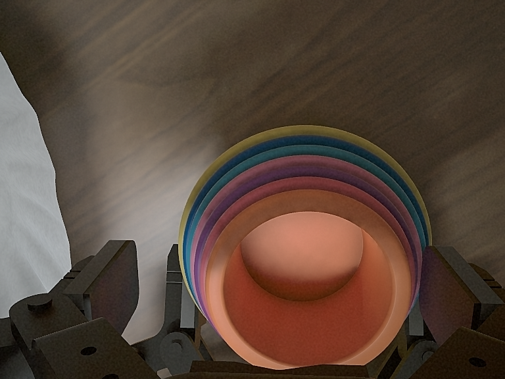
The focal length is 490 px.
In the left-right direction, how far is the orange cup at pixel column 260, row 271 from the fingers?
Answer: Left 6 millimetres.
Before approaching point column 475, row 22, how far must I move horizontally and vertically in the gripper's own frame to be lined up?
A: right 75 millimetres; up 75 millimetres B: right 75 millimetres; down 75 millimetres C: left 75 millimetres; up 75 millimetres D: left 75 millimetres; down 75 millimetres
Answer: A
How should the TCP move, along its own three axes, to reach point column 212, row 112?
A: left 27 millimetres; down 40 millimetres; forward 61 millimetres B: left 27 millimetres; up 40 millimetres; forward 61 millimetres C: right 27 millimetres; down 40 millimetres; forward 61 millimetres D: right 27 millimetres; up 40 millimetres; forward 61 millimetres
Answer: B
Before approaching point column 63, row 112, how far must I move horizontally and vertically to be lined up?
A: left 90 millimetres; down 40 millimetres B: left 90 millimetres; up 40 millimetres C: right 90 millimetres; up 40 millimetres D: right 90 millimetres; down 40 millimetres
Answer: B
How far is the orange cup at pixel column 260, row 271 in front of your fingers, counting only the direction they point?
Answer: 22 millimetres.
